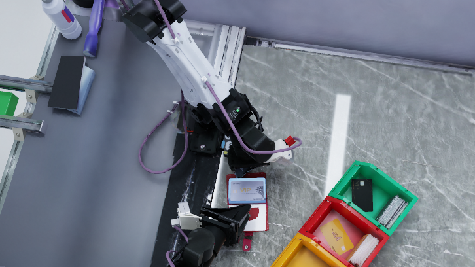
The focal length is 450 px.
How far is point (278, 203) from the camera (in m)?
1.181
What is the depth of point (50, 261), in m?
1.150
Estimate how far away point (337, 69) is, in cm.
127.7
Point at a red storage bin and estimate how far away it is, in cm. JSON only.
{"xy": [356, 220], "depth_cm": 111.9}
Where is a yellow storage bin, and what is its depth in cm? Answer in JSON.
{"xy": [309, 260], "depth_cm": 114.0}
